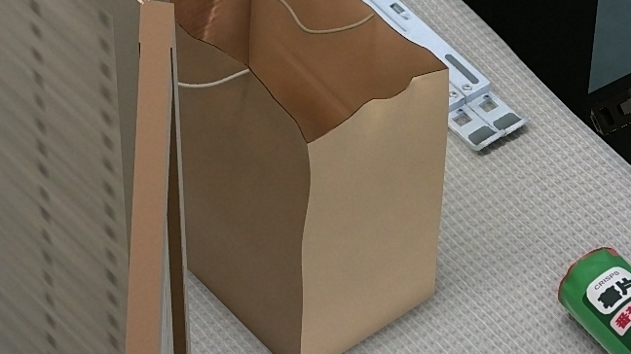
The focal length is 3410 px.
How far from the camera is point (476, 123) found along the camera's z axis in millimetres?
3132

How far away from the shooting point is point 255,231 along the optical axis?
2.866 meters

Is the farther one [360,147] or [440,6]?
[440,6]

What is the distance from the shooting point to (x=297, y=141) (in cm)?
275.0

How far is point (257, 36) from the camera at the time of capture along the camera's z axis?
3.045 m

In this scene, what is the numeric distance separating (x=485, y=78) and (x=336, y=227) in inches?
15.22

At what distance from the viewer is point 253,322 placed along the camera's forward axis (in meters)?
2.945

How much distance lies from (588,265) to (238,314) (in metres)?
0.307

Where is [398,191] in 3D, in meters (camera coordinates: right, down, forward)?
(0.070, 0.012, 2.856)

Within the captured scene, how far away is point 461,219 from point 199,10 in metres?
0.305

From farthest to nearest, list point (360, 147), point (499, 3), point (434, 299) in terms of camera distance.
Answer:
point (499, 3) → point (434, 299) → point (360, 147)

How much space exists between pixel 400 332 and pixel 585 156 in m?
0.278

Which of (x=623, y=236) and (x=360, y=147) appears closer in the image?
(x=360, y=147)

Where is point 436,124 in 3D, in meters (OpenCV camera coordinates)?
(0.101, -0.043, 2.830)

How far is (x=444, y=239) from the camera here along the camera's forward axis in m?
3.037

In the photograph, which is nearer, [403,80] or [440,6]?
[403,80]

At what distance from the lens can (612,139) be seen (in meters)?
3.933

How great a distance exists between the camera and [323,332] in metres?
2.901

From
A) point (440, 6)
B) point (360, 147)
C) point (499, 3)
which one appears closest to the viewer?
point (360, 147)

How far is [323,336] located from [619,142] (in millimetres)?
1095

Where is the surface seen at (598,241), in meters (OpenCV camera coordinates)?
(0.252, 0.058, 3.038)

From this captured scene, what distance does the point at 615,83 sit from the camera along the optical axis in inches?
157.40

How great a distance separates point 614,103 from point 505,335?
368mm
